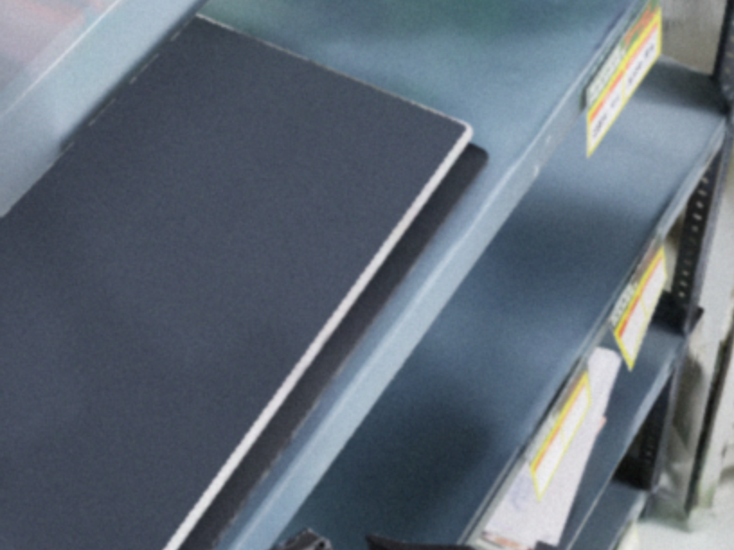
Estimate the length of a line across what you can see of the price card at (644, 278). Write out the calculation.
Actual size ~ 10.7 cm
Opposite edges: (618, 347), (661, 235)
Apparent size = sqrt((661 - 618)**2 + (347 - 235)**2) = 120 px
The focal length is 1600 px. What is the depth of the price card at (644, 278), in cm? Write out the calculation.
Depth = focal length * actual size / apparent size = 1600 * 10.7 / 120 = 142.7 cm
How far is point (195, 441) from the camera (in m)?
0.78
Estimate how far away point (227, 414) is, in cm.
78.5
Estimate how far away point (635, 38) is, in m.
1.02
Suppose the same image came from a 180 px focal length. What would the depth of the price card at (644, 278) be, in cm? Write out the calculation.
Depth = focal length * actual size / apparent size = 180 * 10.7 / 120 = 16.0 cm
